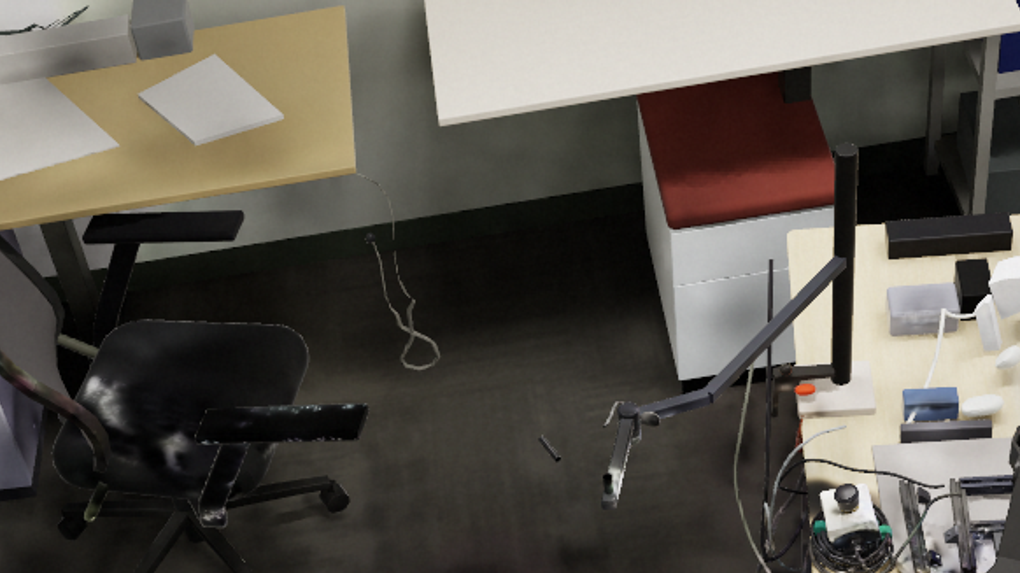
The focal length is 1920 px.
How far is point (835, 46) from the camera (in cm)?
384.9
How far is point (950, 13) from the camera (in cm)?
385.8
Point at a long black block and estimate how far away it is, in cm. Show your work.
Position in the image: (922, 242)
Edge pixels: (885, 240), (1012, 231)
Size in the image = √((1012 - 885)² + (240 - 231)²) = 127 px
Real size ≈ 22.4 cm
Depth = focal length · real size / size in the image = 1920 · 22.4 / 127 = 338.6 cm
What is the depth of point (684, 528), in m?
4.277
